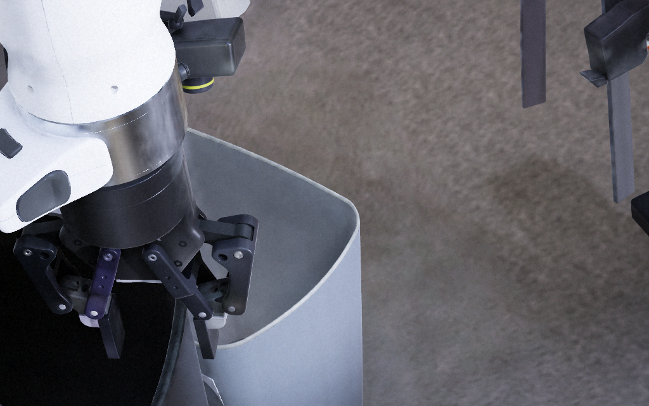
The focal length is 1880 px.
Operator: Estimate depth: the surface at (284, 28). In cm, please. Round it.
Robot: approximately 229cm
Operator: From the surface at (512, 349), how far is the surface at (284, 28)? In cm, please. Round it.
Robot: approximately 60cm
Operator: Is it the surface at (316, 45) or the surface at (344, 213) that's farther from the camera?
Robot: the surface at (316, 45)
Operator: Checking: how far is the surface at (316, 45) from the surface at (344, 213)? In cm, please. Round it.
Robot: approximately 66cm
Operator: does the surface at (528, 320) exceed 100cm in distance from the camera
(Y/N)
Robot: Y
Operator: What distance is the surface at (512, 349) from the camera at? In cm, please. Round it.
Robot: approximately 187cm
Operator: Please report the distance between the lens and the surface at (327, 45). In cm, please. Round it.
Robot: approximately 225cm
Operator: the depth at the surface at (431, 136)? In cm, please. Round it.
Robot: approximately 211cm
